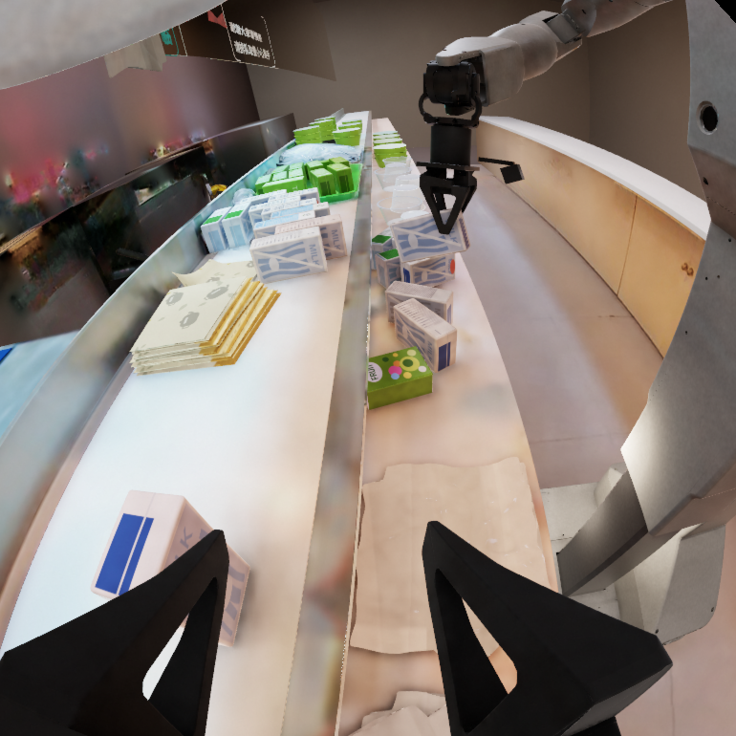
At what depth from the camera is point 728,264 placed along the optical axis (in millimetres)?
261

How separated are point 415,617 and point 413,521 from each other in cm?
10.1

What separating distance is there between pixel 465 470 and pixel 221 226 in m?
0.618

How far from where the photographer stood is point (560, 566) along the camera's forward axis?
74.7 centimetres

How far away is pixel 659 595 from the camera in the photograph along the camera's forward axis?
0.524 m

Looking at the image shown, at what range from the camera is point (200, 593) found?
0.074 m

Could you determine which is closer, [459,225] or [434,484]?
[434,484]

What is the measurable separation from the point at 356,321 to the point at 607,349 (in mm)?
1738

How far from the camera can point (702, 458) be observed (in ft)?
1.046

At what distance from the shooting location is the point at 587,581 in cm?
61.2

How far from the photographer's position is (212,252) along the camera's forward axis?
0.693m

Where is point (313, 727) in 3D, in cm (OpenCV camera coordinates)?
(-2.4, 21.1, 14.7)

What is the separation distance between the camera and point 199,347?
0.401m

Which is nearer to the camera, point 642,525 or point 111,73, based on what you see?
point 111,73

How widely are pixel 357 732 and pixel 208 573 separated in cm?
27.8

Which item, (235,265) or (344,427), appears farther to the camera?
(235,265)

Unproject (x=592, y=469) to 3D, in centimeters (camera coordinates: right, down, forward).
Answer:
(84.1, 36.3, 119.9)
